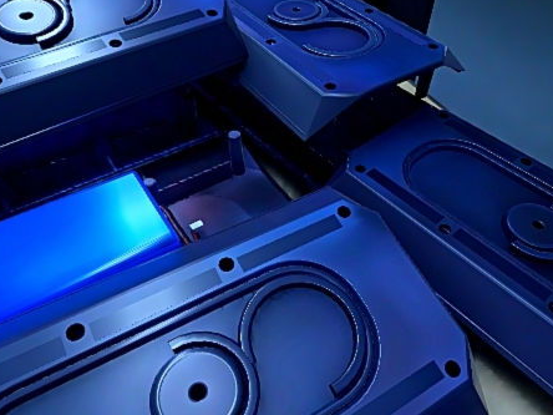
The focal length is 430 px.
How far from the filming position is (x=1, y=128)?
7.02 inches

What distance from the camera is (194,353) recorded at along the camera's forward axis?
0.439 ft

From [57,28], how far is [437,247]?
0.191m

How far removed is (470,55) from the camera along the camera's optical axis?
182.5 centimetres

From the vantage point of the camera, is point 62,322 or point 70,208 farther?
point 70,208

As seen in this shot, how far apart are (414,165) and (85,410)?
17.1 cm

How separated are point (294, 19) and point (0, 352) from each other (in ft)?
0.671

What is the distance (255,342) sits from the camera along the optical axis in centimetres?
14.1

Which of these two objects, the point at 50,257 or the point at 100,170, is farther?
the point at 100,170

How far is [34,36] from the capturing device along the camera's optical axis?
19.6cm

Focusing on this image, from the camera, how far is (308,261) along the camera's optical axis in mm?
154

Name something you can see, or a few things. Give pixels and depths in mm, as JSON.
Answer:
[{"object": "dark rectangular casing", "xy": [318, 47], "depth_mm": 227}]

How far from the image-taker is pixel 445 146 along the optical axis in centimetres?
21.9

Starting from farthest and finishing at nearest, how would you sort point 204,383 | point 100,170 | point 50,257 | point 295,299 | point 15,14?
point 100,170 > point 15,14 > point 50,257 > point 295,299 > point 204,383

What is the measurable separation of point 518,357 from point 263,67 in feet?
0.555

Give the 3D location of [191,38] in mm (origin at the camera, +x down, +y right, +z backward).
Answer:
(-80, -40, -209)

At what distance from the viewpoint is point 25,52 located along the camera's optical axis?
0.194 metres

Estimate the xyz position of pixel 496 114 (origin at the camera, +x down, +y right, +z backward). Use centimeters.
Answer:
(-34.0, 80.3, -153.9)
